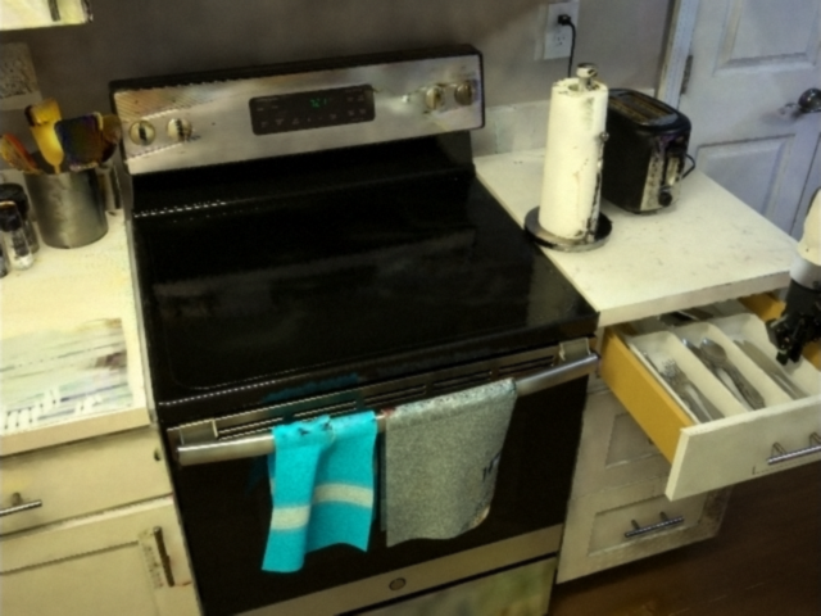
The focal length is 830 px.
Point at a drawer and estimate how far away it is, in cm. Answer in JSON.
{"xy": [703, 458], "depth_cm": 133.2}
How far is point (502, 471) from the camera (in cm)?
161.1
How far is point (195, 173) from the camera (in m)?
1.684
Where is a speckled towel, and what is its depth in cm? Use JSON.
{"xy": [445, 498], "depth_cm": 147.2}
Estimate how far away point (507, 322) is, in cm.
142.2
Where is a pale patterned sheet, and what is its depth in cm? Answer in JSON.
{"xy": [68, 361], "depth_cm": 132.1}
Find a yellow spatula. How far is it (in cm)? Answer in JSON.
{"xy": [45, 135], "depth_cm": 145.8}
